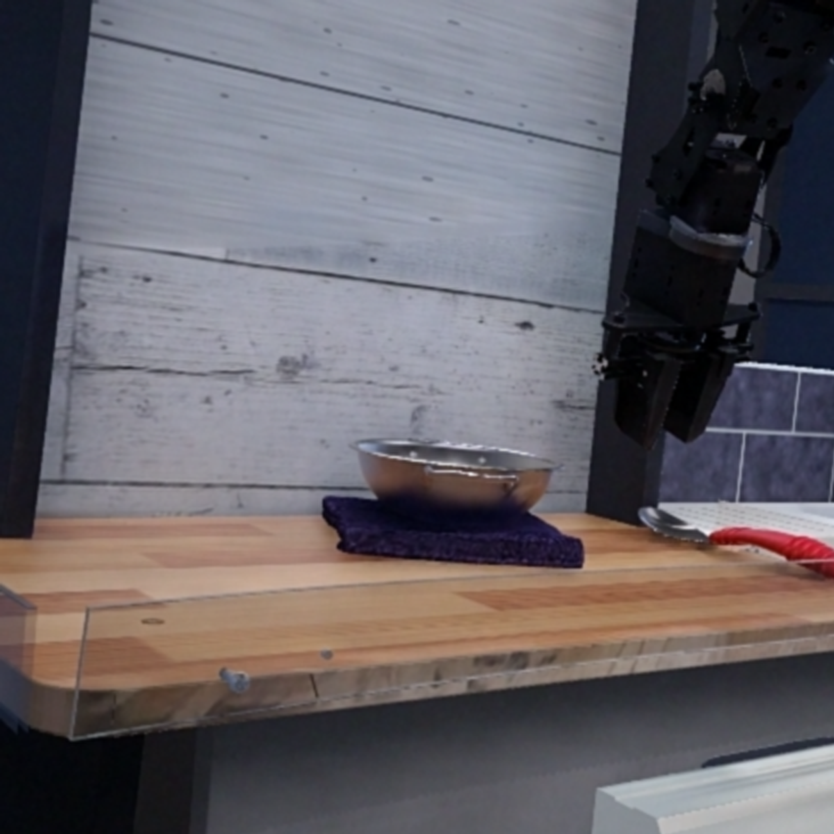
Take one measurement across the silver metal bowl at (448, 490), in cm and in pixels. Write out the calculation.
Real span: about 8.1 cm
Edge pixels: (362, 473), (543, 494)
Span in the image = sqrt((543 - 362)^2 + (494 - 473)^2) = 182 px
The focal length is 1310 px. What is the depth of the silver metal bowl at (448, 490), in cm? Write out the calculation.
Depth = focal length * real span / span in the image = 1310 * 8.1 / 182 = 58.3 cm
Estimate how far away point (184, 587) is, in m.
0.457
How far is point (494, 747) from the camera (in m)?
0.440
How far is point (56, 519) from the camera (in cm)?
56.4
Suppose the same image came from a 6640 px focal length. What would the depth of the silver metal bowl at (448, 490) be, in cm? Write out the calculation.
Depth = focal length * real span / span in the image = 6640 * 8.1 / 182 = 295.5 cm
